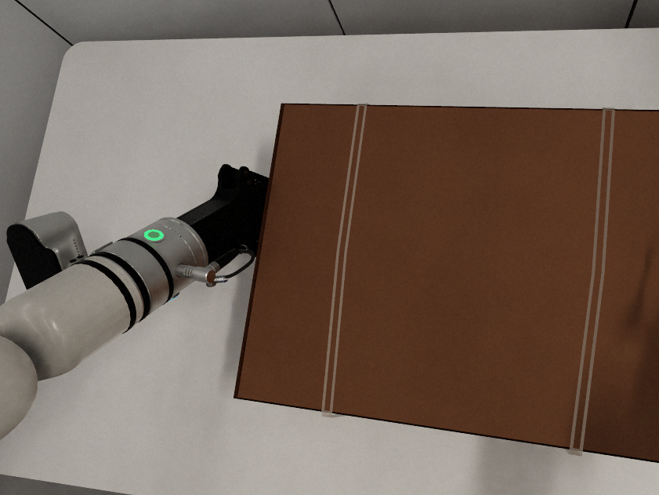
distance pixel (159,267) and pixel (307,278)
[millimetres] Reply in plain English. -> As the crow flies, pixel (159,267) to pixel (307,278) is 136 millimeters.
Work out how far the brown cardboard box near (584,303) is from the camera's viewpoint. [millimetres] Reply in plain English. -> From where the picture was taken, the brown cardboard box near (584,303) is about 423 millimeters away.
Is pixel (79,251) further back in the scene than pixel (288,57)? -> No.
Say whether pixel (262,185) is located less than 700 millimeters from the camera that shot this. -> Yes.
Determine whether pixel (159,267) or pixel (307,278) is closer to the camera. Reply in plain English. -> Looking at pixel (159,267) and pixel (307,278), the camera sits closer to pixel (159,267).
